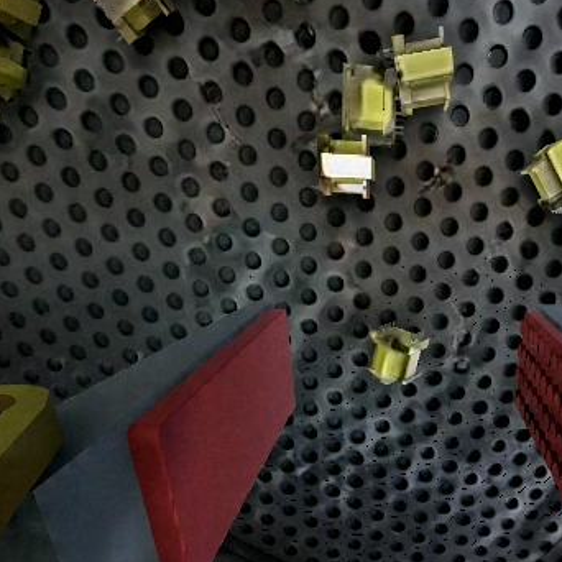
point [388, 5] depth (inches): 5.8
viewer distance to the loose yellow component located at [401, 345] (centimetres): 14.2
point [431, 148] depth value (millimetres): 149
